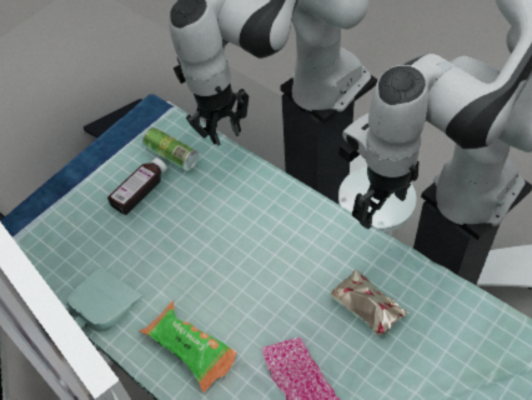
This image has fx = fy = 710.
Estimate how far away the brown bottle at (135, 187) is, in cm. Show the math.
Real size ≈ 14.9 cm
Endpoints: (114, 208), (158, 166)
Size in the image = √((158 - 114)² + (208 - 166)²) = 61 px
Distance from the camera = focal length × real size / size in the image = 710 × 14.9 / 61 = 173.4 cm
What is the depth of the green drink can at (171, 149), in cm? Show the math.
Real size ≈ 15.4 cm
Endpoints: (144, 133), (196, 163)
Size in the image = √((196 - 144)² + (163 - 133)²) = 60 px
Distance from the camera = focal length × real size / size in the image = 710 × 15.4 / 60 = 182.2 cm
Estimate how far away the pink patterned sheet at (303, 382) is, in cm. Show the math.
Real size ≈ 9.2 cm
Endpoints: (281, 391), (323, 375)
Size in the image = √((323 - 281)² + (391 - 375)²) = 45 px
Distance from the camera = focal length × real size / size in the image = 710 × 9.2 / 45 = 145.2 cm
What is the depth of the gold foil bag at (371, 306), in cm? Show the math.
Real size ≈ 14.3 cm
Endpoints: (342, 281), (393, 324)
Size in the image = √((393 - 342)² + (324 - 281)²) = 67 px
Distance from the camera = focal length × real size / size in the image = 710 × 14.3 / 67 = 151.5 cm
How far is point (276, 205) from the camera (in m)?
1.714
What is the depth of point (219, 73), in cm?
131.7
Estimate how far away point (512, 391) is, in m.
1.416
